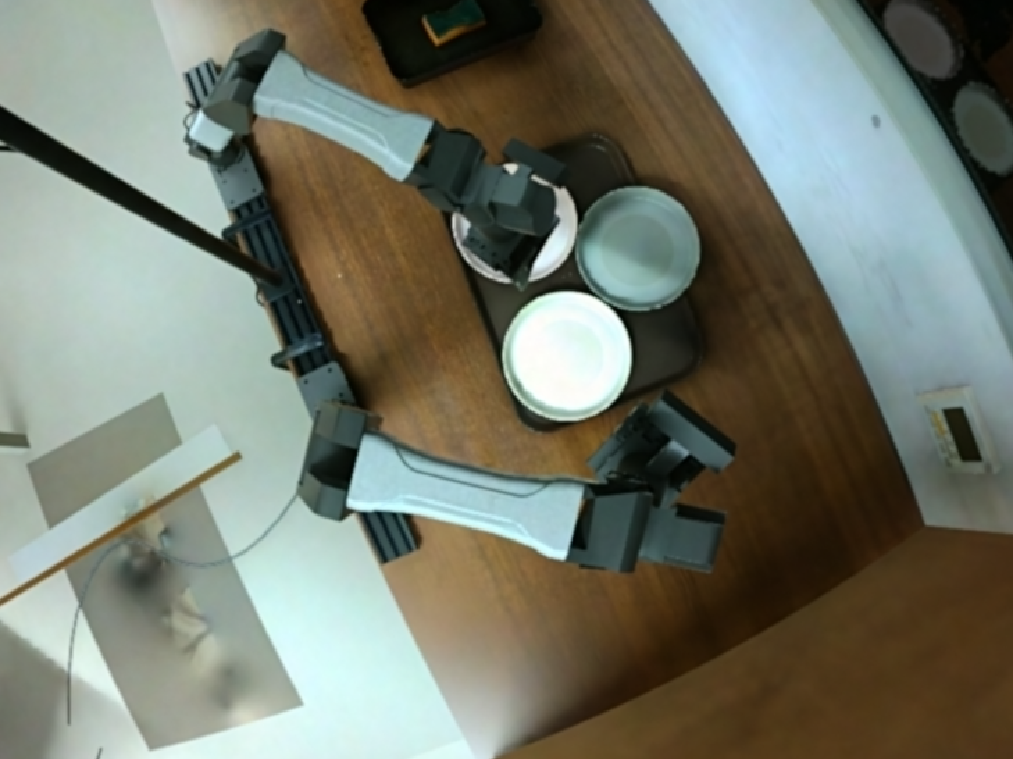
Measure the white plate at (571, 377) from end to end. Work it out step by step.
Physical span ≈ 18.5 cm
Edges: (566, 291), (566, 419)
Span in pixels = 419 − 291 = 128 px
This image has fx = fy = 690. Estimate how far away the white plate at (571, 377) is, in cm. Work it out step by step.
Distance = focal length × physical span ÷ span in pixels = 690 × 18.5 ÷ 128 = 99.7 cm
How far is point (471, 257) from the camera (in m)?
1.03
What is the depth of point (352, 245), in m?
1.06
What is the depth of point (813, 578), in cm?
88.9
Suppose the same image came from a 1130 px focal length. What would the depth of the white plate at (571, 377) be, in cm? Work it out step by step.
Distance = focal length × physical span ÷ span in pixels = 1130 × 18.5 ÷ 128 = 163.3 cm
